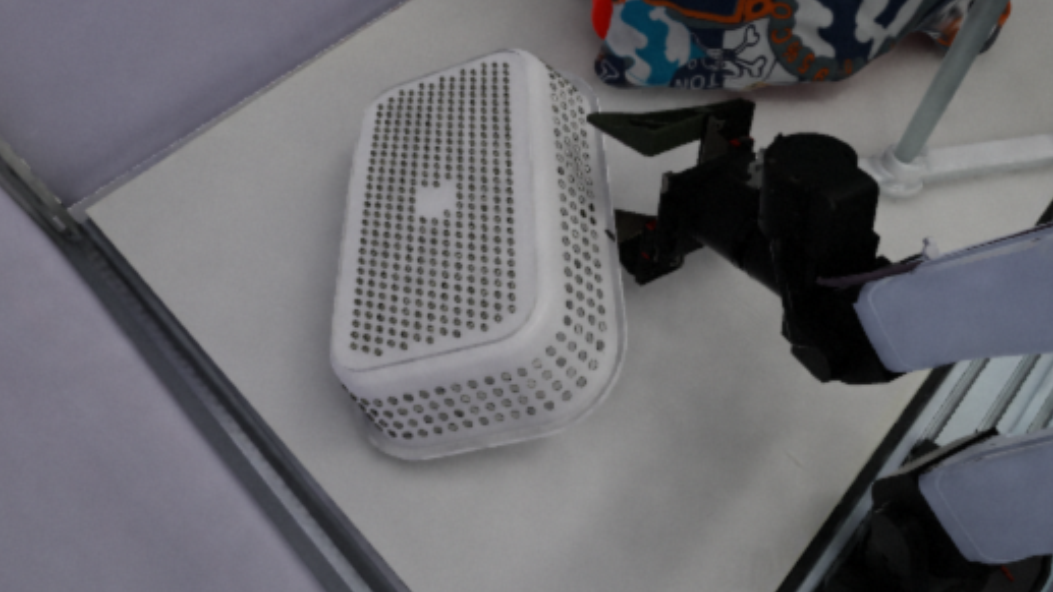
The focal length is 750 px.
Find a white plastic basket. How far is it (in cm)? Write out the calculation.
Pixel: (445, 151)
Opposite edges: (446, 67), (491, 447)
Size in pixels = √((491 - 446)² + (447 - 67)²) = 383 px
Actual size ≈ 34.5 cm
Depth = focal length × actual size / size in pixels = 750 × 34.5 / 383 = 67.6 cm
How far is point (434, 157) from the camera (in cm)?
65.3
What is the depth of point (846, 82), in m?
0.854
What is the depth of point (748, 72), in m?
0.784
